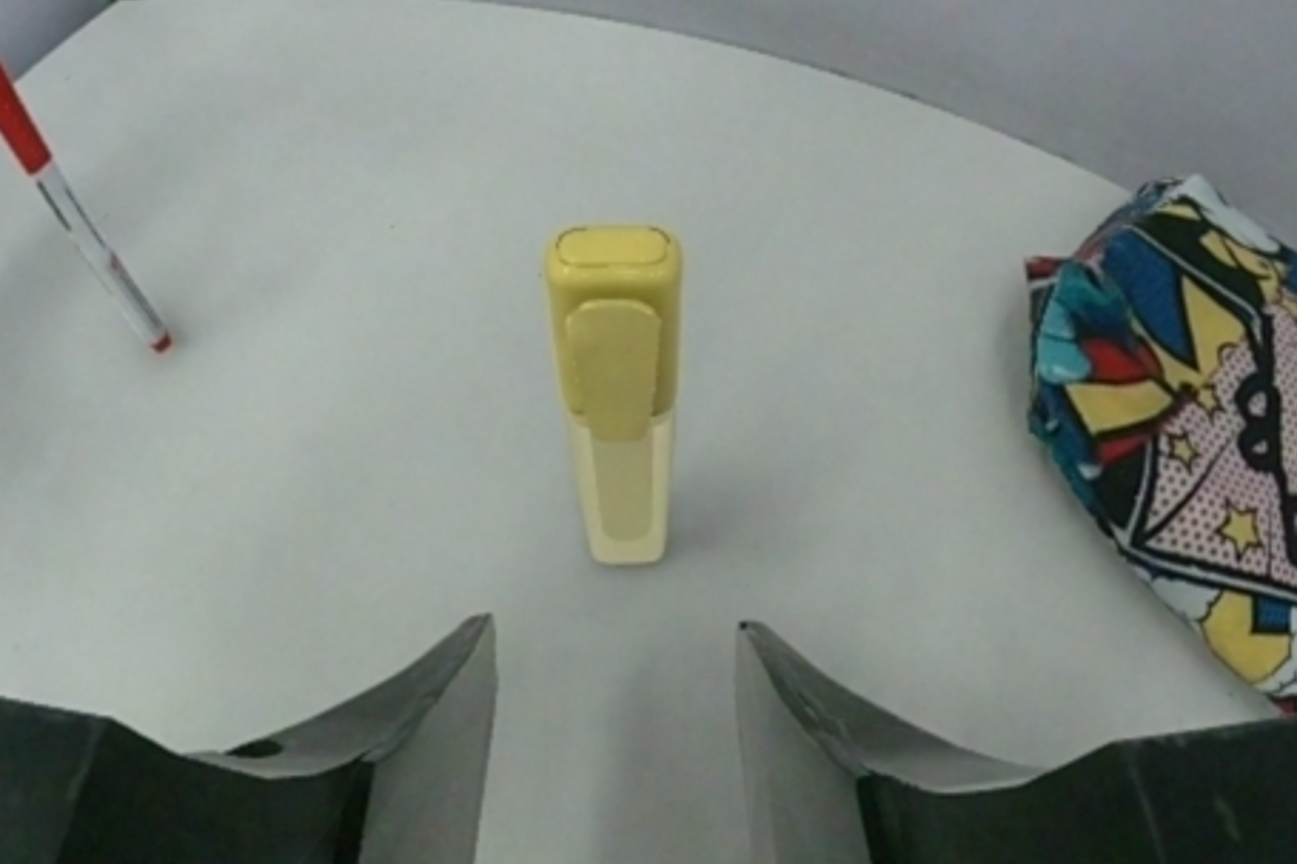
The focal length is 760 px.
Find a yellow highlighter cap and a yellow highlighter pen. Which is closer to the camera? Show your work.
Yellow highlighter cap: at (634, 278), depth ~ 11.7 cm
Yellow highlighter pen: at (602, 469), depth ~ 17.1 cm
Compare the depths: 11.7 < 17.1
Answer: yellow highlighter cap
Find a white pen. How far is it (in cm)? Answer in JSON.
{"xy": [92, 243], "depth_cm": 20.5}
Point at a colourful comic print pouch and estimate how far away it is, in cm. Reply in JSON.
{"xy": [1272, 426], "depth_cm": 20.9}
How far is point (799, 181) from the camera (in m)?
0.301
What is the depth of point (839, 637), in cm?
21.4
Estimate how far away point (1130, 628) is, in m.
0.214
